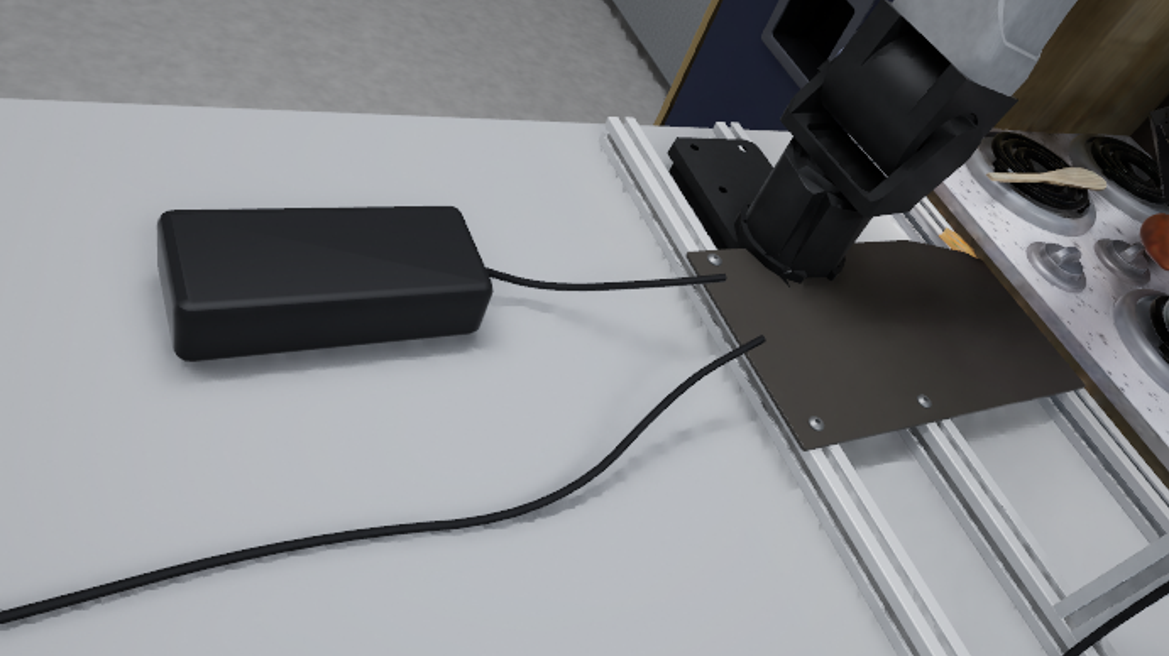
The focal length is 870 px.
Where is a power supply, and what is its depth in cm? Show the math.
Pixel: (312, 252)
Opposite edges: (161, 286), (490, 278)
Apparent span = sqrt((490 - 161)**2 + (286 - 278)**2) = 329 px
True span ~ 13.0 cm
Distance from the camera = focal length * true span / apparent span = 870 * 13.0 / 329 = 34.4 cm
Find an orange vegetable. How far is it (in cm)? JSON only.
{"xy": [1164, 239], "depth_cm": 76.3}
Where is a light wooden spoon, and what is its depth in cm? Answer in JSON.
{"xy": [1071, 180], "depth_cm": 77.8}
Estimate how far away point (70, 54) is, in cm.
129.4
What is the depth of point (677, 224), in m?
0.50
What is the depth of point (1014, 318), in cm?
56.6
